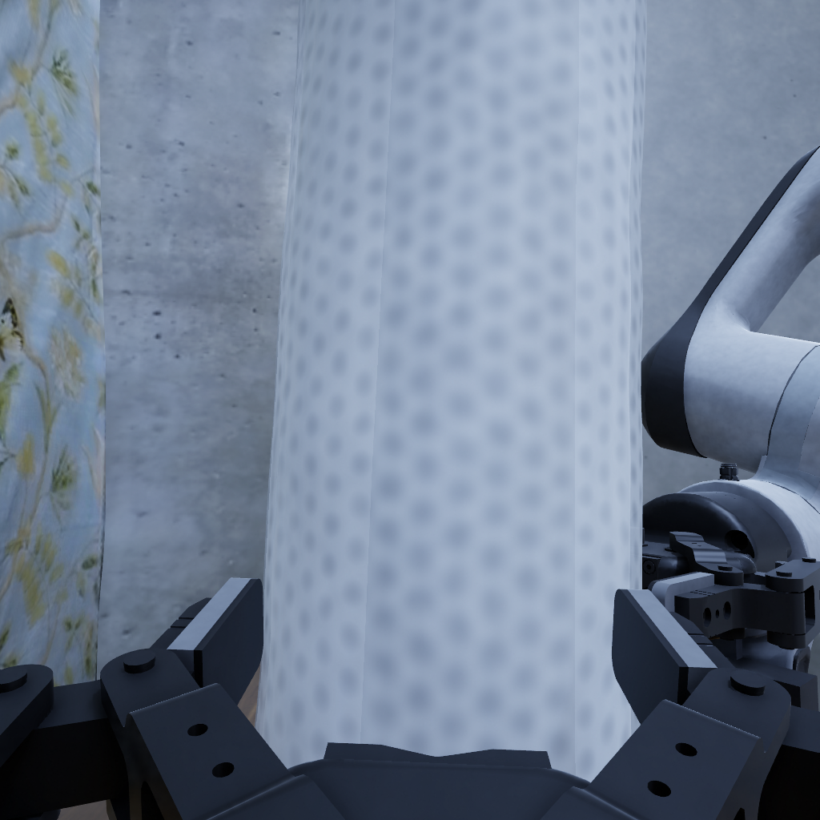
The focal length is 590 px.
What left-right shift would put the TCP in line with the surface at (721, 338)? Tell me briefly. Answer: 19.9 centimeters right to line up with the surface at (721, 338).
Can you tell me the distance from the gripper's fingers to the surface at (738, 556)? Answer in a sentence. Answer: It measures 18.5 centimeters.
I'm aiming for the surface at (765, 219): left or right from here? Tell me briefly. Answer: The surface at (765, 219)? right.
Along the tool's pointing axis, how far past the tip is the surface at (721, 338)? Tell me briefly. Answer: Estimated 28.2 centimeters.
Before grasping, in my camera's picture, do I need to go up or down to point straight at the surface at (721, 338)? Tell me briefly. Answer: In the picture, up.
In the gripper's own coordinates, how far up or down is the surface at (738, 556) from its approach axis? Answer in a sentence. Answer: The TCP, moving up or down in the gripper frame to center on the surface at (738, 556), needs to go 2.8 centimeters down.
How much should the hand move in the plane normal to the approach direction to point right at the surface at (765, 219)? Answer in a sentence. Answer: The sideways and vertical offset from the gripper's axis to the surface at (765, 219) is 24.4 centimeters right and 16.1 centimeters up.
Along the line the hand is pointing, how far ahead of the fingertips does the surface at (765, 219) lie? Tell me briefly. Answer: 31.9 centimeters from the fingertips.
